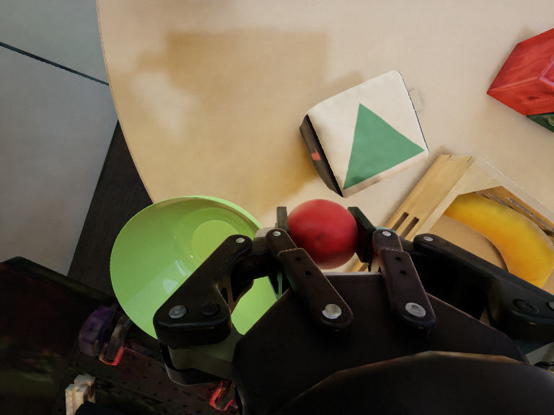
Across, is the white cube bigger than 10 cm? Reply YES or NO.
NO
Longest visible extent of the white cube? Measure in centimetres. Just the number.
13.4
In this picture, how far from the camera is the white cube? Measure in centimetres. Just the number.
19.1
